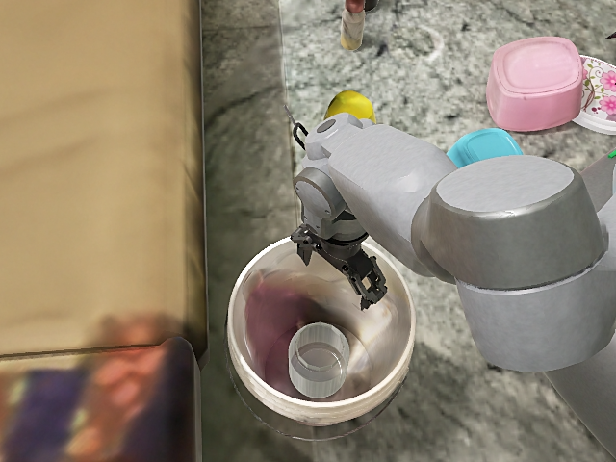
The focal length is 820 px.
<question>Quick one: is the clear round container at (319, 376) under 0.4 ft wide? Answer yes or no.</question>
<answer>yes</answer>
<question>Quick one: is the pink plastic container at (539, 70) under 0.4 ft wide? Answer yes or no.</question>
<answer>no</answer>
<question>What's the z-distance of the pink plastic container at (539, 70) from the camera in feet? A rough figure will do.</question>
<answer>5 ft</answer>
